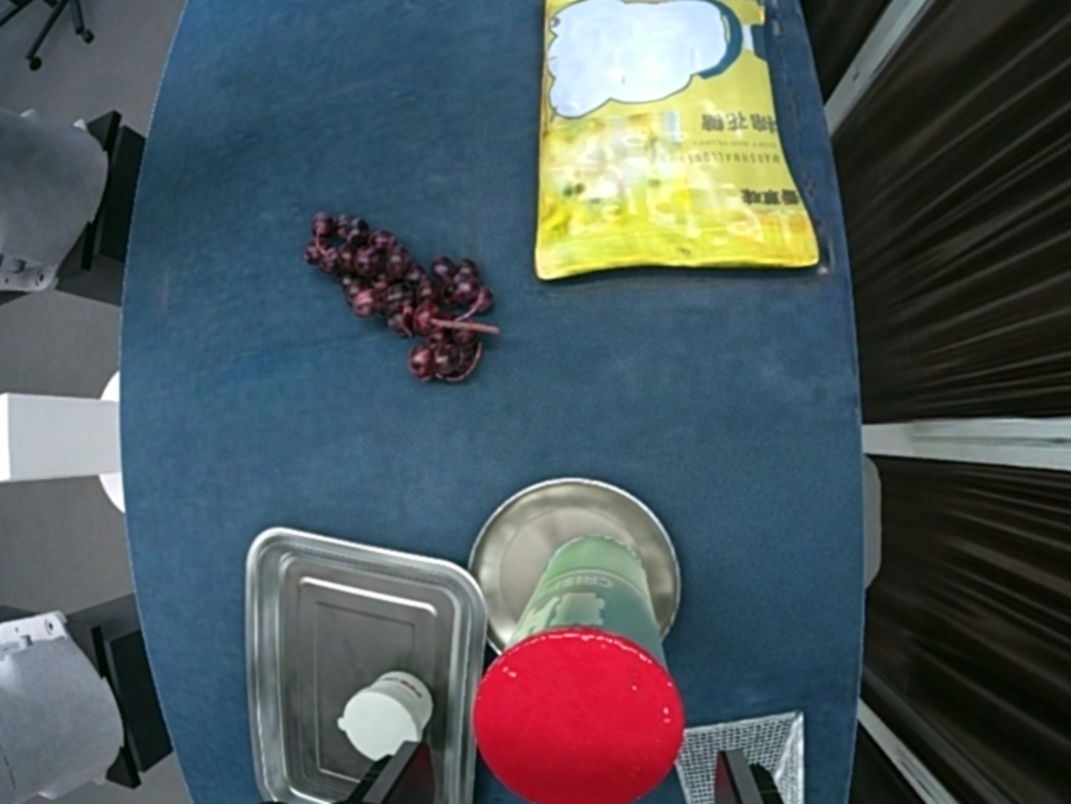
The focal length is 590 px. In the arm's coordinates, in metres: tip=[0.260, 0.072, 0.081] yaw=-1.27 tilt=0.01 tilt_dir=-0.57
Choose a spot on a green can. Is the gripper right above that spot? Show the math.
Green can: pixel (601, 742)
Where the gripper would land: (575, 740)
Error right in the image ~ 0.008 m
Error up in the image ~ 0.000 m
Image right, in the arm's axes = (cos(yaw), sin(yaw)) = (cos(-1.27), sin(-1.27)) = (0.296, -0.955)
Image up, in the arm's axes = (-sin(yaw), cos(yaw)) = (0.955, 0.296)
Move = error right * image right + error up * image up = 0.008 * (0.296, -0.955) + 0.000 * (0.955, 0.296) = (0.002, -0.008) m
Goal = tip + move = (0.260, 0.072) + (0.002, -0.008) = (0.262, 0.064) m
Length of the move = sqrt(0.002**2 + (-0.008)**2) = 0.008 m
Lined up (within 0.02 m)? 0.008 < 0.02, so yes
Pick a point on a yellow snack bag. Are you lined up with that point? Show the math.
Yellow snack bag: pixel (722, 185)
Where the gripper would land: (575, 740)
Error right in the image ~ 0.080 m
Error up in the image ~ 0.259 m
Image right, in the arm's axes = (cos(yaw), sin(yaw)) = (cos(-1.27), sin(-1.27)) = (0.296, -0.955)
Image up, in the arm's axes = (-sin(yaw), cos(yaw)) = (0.955, 0.296)
Move = error right * image right + error up * image up = 0.080 * (0.296, -0.955) + 0.259 * (0.955, 0.296) = (0.271, 0.000) m
Goal = tip + move = (0.260, 0.072) + (0.271, 0.000) = (0.531, 0.072) m
Length of the move = sqrt(0.271**2 + 0.000**2) = 0.271 m
Lined up (within 0.02 m)? 0.271 >= 0.02, so no
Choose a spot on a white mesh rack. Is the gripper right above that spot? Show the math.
White mesh rack: pixel (792, 747)
Where the gripper would land: (575, 740)
Error right in the image ~ 0.136 m
Error up in the image ~ -0.111 m
Image right, in the arm's axes = (cos(yaw), sin(yaw)) = (cos(-1.27), sin(-1.27)) = (0.296, -0.955)
Image up, in the arm's axes = (-sin(yaw), cos(yaw)) = (0.955, 0.296)
Move = error right * image right + error up * image up = 0.136 * (0.296, -0.955) + (-0.111) * (0.955, 0.296) = (-0.066, -0.163) m
Goal = tip + move = (0.260, 0.072) + (-0.066, -0.163) = (0.194, -0.091) m
Length of the move = sqrt((-0.066)**2 + (-0.163)**2) = 0.176 m
Lined up (within 0.02 m)? 0.176 >= 0.02, so no
